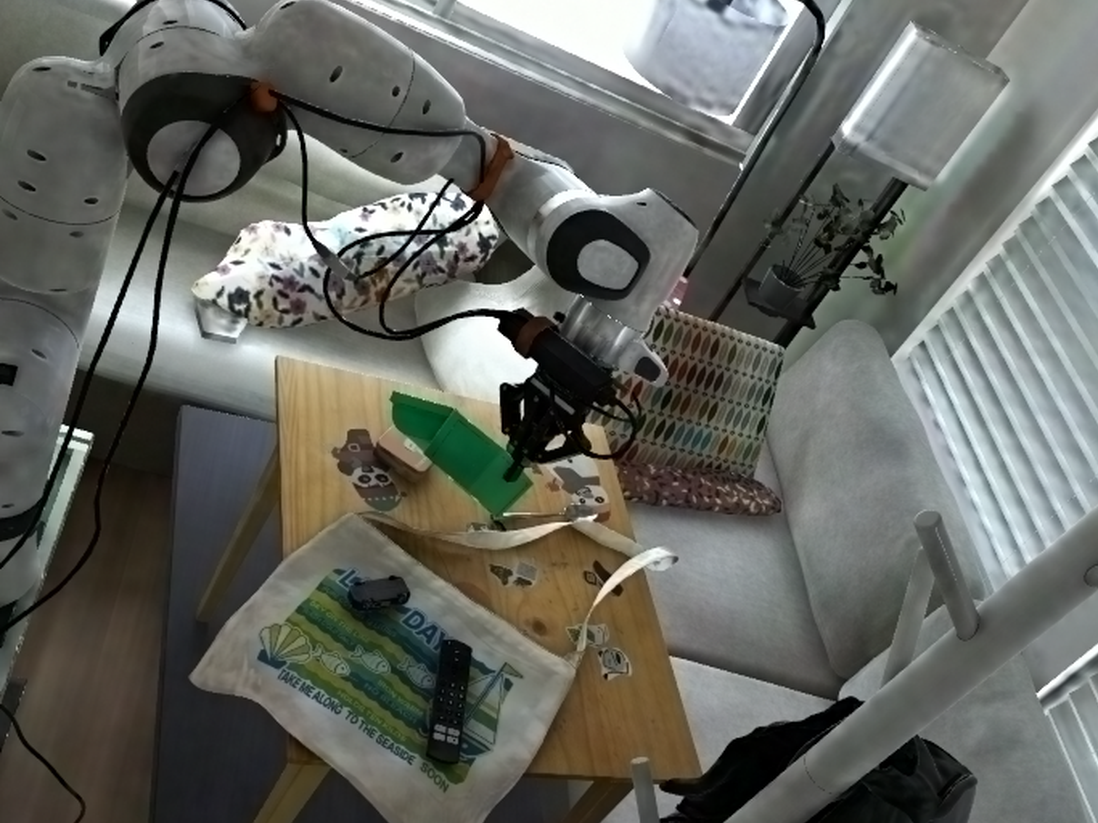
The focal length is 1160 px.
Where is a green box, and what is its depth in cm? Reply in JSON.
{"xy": [454, 452], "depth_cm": 128.1}
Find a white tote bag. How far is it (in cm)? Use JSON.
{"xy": [352, 724], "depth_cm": 120.0}
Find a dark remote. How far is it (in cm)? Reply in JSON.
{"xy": [442, 706], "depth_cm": 125.0}
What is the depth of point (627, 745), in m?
1.36
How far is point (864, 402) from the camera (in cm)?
268.1
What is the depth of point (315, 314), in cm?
236.5
